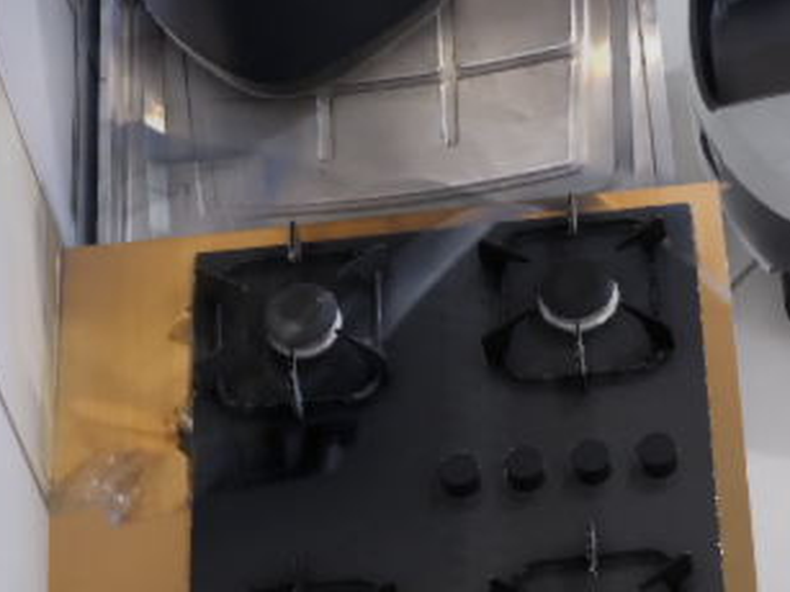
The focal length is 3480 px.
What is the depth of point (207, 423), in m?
2.96
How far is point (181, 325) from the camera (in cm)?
304.0
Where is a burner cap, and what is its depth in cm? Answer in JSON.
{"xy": [294, 307], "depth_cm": 299.6}
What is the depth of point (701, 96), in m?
3.93
